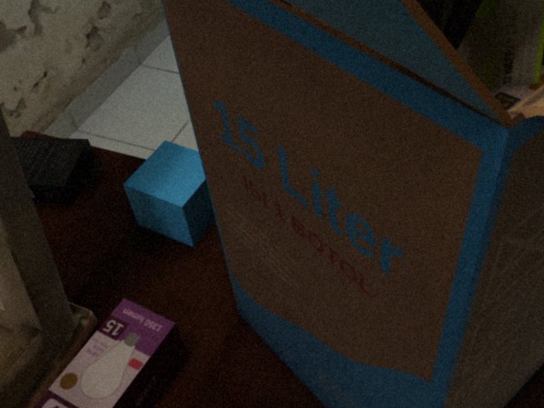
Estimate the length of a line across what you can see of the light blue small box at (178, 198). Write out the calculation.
Physical span ≈ 11.2 cm
Opposite edges: (142, 164), (209, 227)
Span in the image = √((209 − 142)² + (227 − 164)²) = 92 px
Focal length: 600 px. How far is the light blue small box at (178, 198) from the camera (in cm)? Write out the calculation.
Depth = focal length × physical span / span in the image = 600 × 11.2 / 92 = 73.0 cm
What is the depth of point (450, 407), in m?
0.389
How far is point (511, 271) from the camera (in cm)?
30.4
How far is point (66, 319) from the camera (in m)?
0.619
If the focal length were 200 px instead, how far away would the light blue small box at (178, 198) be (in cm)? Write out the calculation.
Depth = focal length × physical span / span in the image = 200 × 11.2 / 92 = 24.3 cm
